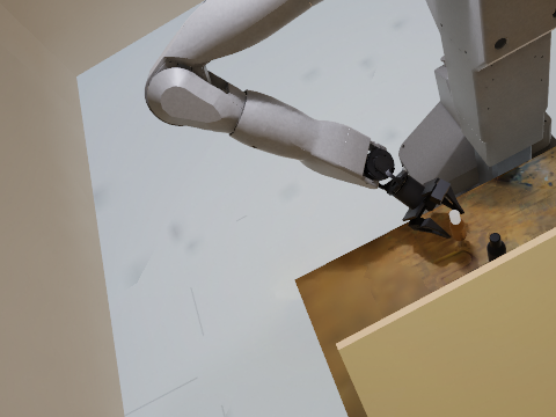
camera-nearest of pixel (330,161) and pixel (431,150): Pixel (330,161)
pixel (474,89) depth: 45.2in
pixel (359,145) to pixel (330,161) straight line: 3.1in
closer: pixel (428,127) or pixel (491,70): Pixel (491,70)
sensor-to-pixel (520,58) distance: 43.5in
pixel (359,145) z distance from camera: 41.7in
